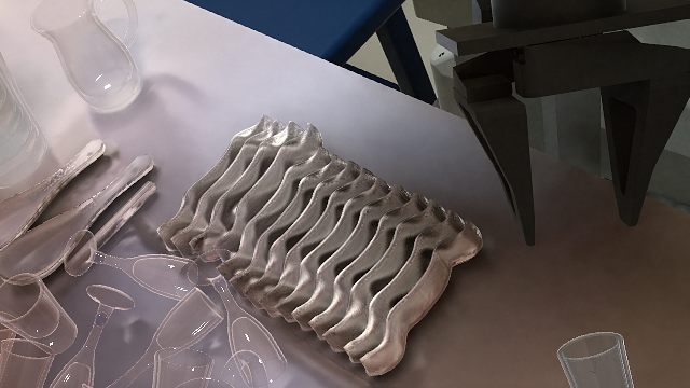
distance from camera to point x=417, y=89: 137.8 cm
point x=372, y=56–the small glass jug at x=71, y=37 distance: 123.7 cm
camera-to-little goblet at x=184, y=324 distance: 48.0 cm
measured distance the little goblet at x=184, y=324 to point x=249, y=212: 8.5 cm
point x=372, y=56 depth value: 179.3 cm
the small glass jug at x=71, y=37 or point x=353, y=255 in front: Point x=353, y=255
